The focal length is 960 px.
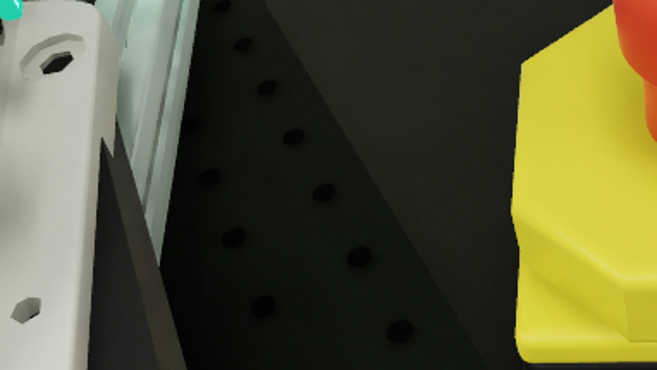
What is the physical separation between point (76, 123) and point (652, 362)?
134 mm

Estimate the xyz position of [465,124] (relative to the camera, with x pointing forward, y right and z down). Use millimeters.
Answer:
(273, 39, -17)

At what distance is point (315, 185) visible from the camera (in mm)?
257

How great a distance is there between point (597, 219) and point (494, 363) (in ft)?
0.23

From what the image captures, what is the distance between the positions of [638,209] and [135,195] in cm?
12.2

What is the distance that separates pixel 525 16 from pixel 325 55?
0.215 ft

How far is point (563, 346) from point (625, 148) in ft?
0.12

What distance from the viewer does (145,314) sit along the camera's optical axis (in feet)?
0.61

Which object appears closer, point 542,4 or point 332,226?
point 332,226

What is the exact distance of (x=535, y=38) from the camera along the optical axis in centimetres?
28.9

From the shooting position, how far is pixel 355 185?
0.828 ft

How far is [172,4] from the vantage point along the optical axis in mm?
300

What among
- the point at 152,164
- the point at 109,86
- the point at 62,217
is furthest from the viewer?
the point at 152,164

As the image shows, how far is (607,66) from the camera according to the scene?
182 millimetres

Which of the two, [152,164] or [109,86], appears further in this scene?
[152,164]

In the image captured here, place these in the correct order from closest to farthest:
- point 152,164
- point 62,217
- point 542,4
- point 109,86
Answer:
point 62,217
point 109,86
point 152,164
point 542,4

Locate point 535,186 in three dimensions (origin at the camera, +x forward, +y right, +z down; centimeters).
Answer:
(16.7, 3.6, 0.0)

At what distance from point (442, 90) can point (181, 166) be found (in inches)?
3.09

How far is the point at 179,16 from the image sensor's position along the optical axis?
0.32m

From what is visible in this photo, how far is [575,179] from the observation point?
16.6cm

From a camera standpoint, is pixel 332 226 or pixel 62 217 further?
pixel 332 226

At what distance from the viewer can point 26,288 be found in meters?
0.19

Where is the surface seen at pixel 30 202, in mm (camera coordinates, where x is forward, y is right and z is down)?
(209, -61, 3)
